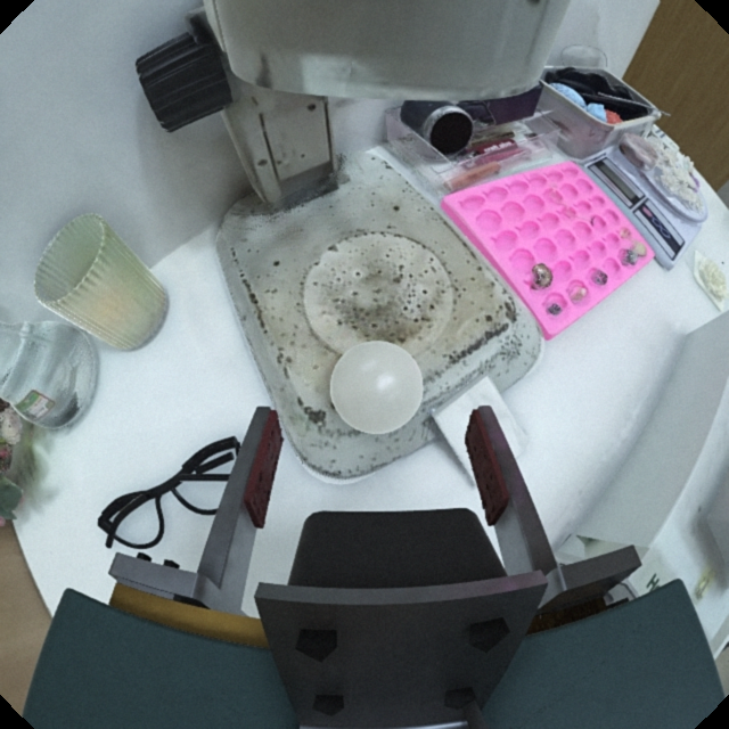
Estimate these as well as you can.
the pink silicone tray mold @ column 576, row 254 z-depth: 0.235 m.
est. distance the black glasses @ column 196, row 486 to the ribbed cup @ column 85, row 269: 0.177 m.
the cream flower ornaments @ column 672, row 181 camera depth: 0.234 m.
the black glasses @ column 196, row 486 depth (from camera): 0.187 m.
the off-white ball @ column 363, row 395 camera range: 0.148 m.
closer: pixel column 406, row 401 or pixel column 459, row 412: Pixel column 406, row 401.
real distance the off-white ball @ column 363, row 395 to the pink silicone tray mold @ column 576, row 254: 0.225 m.
